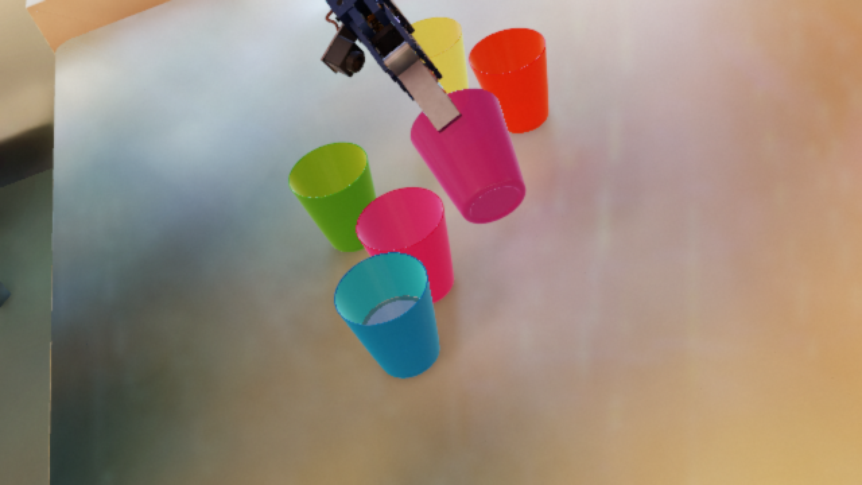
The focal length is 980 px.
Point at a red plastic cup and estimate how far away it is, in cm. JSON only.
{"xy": [496, 58], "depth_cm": 99.9}
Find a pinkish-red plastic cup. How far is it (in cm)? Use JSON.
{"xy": [418, 236], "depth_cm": 87.8}
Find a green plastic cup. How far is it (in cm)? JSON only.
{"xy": [337, 202], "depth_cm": 87.8}
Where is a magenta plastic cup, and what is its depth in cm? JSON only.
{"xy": [466, 146], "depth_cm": 73.5}
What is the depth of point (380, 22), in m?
0.76
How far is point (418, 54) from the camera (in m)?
0.75
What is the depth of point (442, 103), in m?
0.74
